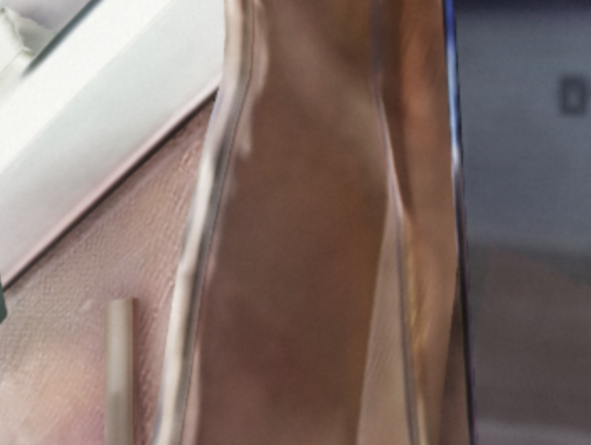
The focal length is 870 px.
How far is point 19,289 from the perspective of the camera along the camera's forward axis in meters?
0.318

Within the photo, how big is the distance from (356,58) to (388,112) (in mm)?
18

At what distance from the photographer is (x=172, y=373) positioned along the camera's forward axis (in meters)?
0.136

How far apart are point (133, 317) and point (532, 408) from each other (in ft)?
0.492

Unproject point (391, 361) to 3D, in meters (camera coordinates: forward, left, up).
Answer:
(0.194, -0.021, -0.031)

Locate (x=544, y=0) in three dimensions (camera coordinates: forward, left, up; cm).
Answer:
(13.8, -4.0, 3.5)

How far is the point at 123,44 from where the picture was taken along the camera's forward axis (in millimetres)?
250

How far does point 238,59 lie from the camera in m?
0.142

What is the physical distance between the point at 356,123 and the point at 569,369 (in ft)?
0.205

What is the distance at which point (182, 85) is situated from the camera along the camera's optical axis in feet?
0.896

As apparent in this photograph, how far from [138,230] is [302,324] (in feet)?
0.468

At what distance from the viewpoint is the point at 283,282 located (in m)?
0.155

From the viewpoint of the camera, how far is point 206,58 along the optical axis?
0.879ft

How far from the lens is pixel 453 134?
15.5 cm

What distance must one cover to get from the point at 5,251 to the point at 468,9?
205mm

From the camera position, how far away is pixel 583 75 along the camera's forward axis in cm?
14.0

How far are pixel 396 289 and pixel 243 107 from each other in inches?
2.60

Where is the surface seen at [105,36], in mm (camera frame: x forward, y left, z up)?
(255, 53, 52)
